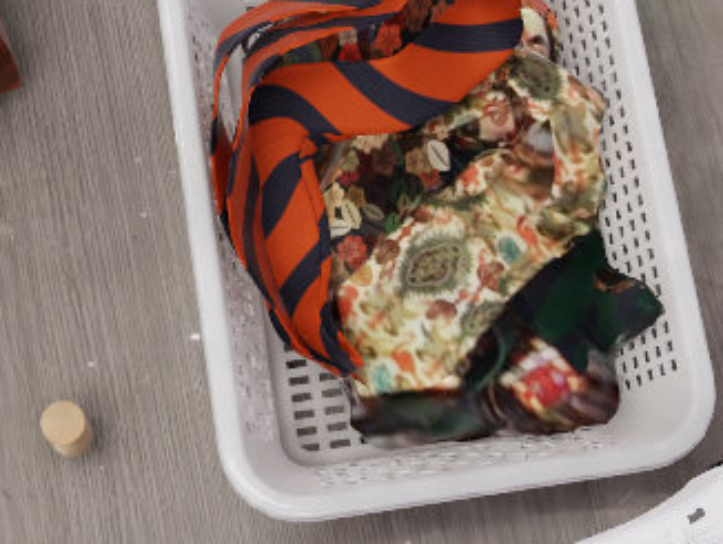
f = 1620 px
A string stretched from the dark green tie at <586, 291> to the point at <575, 129> would measure 4 inches.
A string stretched from the beige floral tie at <522, 180> to the dark floral tie at <395, 172> would measure 3 inches.
A string stretched from the point at <116, 516> to the point at <382, 254> would measure 8 inches.
A string stretched from the point at <553, 371> to the point at <355, 240> would measure 5 inches.
A string stretched from the point at <54, 438> to the point at <460, 243> would measure 10 inches.
From the look of it, the dark floral tie at <395, 172> is 36 inches from the camera.
Looking through the camera, the point at <553, 371> is about 35 inches away.
